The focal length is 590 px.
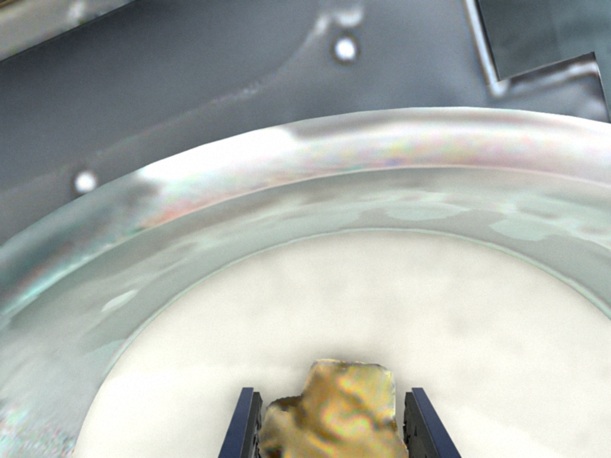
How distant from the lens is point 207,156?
0.353ft

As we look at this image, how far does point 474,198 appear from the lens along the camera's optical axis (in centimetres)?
14.1

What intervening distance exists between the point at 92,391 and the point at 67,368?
0.030 metres

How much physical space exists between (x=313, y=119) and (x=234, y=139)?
0.015m

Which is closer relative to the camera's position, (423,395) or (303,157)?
(303,157)

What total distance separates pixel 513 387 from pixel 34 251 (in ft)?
0.529

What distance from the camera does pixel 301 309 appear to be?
0.649 ft

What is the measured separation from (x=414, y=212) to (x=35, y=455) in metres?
0.140

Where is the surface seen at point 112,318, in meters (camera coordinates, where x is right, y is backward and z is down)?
(-0.055, -0.169, 0.026)

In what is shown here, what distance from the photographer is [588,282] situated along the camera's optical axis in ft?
0.606

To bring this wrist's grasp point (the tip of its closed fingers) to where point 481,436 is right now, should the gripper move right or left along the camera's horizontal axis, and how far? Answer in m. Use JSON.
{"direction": "right", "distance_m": 0.053}

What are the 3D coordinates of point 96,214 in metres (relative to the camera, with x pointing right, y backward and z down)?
(-0.039, -0.108, -0.003)

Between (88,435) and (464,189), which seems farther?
(88,435)

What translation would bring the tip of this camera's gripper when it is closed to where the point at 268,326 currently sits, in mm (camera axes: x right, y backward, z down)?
(-21, -9, -31)

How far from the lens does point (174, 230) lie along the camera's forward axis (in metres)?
0.124

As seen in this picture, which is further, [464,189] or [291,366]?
[291,366]

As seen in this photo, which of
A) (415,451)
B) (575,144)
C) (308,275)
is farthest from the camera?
(308,275)

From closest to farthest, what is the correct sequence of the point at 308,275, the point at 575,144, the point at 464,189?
the point at 575,144
the point at 464,189
the point at 308,275

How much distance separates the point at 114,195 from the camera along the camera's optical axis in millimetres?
108

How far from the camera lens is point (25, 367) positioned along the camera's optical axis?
0.148m

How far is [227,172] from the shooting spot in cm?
10.9

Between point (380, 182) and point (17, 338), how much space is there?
0.287 feet

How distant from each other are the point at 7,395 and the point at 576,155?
5.72 inches

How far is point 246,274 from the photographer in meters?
0.196

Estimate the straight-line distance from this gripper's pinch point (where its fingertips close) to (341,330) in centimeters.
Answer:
3.1

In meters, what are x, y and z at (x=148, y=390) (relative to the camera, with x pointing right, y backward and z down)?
(-0.054, -0.203, 0.056)
